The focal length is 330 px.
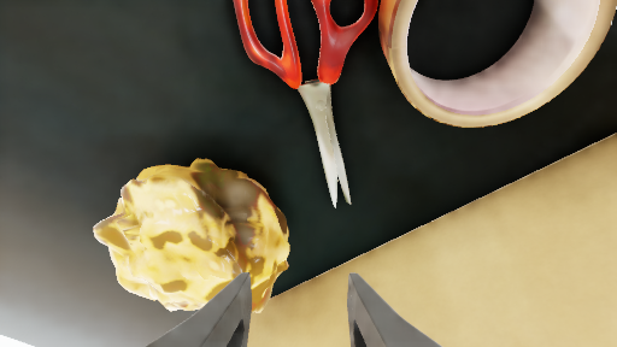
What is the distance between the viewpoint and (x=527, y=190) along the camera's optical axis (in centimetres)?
20.9

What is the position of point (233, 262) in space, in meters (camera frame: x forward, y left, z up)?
(0.191, 0.044, -0.052)

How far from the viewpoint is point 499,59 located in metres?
0.179

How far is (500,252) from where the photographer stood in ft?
0.633

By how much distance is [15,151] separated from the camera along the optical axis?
0.241 meters

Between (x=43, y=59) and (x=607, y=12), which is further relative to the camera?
(x=43, y=59)

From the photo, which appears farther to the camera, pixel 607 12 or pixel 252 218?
pixel 252 218

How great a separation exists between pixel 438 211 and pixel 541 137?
0.080 metres

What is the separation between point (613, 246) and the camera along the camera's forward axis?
0.157 metres

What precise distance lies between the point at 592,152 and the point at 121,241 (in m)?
0.290

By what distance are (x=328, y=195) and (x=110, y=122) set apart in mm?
159

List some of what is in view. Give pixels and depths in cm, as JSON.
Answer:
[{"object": "red-handled scissors", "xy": [329, 29], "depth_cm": 16.9}, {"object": "brown packing tape roll", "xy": [547, 35], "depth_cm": 15.2}]

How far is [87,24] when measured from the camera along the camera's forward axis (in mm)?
186

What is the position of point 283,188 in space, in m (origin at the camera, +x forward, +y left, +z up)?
(0.242, 0.018, -0.011)

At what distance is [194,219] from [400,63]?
136 mm

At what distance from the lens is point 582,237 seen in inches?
6.65

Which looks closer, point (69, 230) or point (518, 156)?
point (518, 156)

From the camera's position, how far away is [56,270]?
1.050 feet
